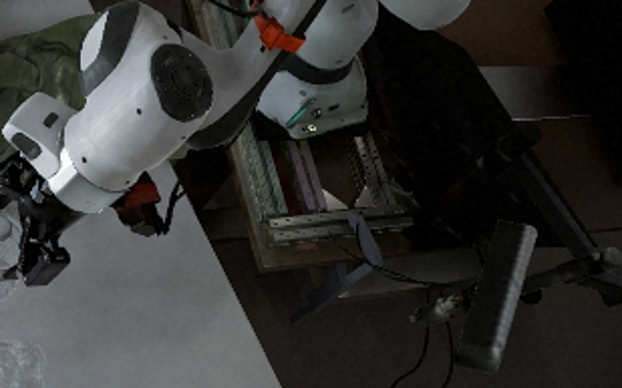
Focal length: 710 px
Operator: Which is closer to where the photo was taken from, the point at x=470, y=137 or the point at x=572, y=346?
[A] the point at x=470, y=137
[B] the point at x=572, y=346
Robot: A
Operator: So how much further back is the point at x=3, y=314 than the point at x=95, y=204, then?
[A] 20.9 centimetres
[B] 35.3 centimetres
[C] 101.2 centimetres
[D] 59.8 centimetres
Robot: A
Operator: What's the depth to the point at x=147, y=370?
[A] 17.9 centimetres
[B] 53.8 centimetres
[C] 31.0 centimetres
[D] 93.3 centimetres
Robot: D
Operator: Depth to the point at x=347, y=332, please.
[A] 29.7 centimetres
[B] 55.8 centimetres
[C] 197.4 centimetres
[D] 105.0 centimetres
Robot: C
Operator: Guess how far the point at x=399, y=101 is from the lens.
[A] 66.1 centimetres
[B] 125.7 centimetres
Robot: B
